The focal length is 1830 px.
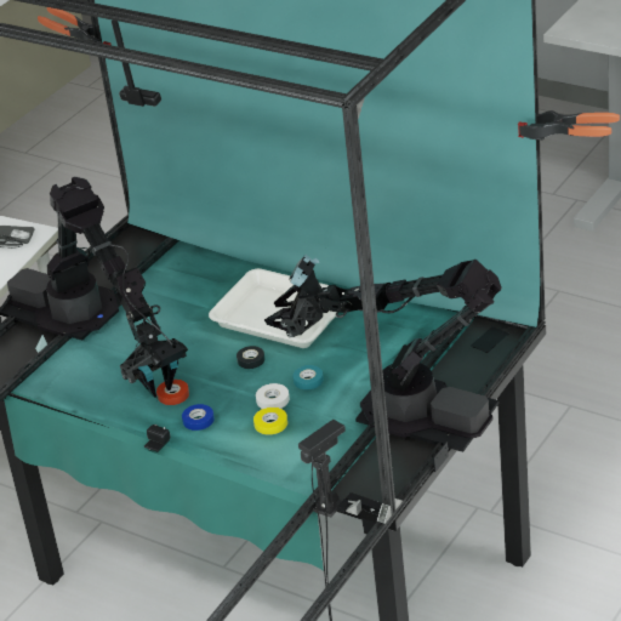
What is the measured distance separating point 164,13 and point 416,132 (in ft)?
2.313

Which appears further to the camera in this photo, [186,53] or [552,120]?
[186,53]

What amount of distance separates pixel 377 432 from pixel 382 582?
50.7cm

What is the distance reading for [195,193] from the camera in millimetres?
4728

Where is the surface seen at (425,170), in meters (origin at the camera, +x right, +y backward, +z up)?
(0.268, -4.282, 0.328)

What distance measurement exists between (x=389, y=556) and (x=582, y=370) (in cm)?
155.8

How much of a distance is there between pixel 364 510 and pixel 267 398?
0.438 meters

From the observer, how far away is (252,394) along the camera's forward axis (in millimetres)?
4272

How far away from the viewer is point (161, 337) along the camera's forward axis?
449.2 centimetres

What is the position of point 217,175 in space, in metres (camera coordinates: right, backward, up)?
(-0.236, -4.650, 0.343)

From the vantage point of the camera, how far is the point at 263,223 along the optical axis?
15.272 ft

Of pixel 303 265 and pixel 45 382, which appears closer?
pixel 303 265

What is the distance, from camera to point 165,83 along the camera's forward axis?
4.567 meters

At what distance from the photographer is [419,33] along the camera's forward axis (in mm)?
3460

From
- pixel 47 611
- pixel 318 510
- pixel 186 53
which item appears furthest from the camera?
pixel 47 611

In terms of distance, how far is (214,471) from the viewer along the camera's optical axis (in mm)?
4072

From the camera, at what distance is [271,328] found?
4.472 metres
